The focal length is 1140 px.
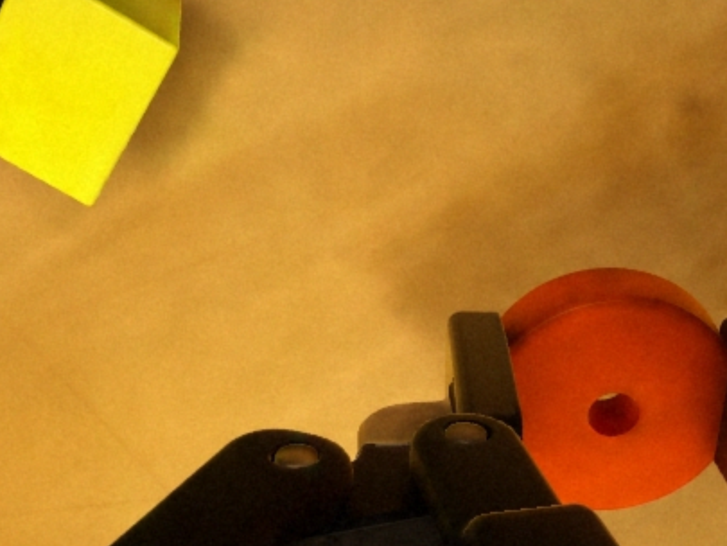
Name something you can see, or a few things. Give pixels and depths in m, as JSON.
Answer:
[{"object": "yellow block", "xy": [94, 20], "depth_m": 0.189}]

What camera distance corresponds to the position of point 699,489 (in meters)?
0.267

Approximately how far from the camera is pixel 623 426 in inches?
6.60

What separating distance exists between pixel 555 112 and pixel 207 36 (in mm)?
70

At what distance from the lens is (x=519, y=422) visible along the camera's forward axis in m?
0.132

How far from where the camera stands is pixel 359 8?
217 millimetres

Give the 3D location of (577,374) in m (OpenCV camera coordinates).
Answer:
(0.030, 0.014, 0.162)

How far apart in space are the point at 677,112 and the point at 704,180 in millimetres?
16

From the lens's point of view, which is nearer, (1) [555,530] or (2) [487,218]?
(1) [555,530]

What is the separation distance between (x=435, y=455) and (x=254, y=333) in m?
0.135

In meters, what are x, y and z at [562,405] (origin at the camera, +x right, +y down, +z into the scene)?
(0.029, 0.019, 0.164)

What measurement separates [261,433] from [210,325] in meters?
0.129

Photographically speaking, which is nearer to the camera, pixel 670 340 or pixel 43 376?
pixel 670 340

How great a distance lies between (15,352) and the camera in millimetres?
253

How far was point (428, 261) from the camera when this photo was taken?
0.791ft

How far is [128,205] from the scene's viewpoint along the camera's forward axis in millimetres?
236

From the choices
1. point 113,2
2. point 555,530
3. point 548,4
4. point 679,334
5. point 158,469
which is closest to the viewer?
point 555,530

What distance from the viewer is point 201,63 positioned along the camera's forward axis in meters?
0.223
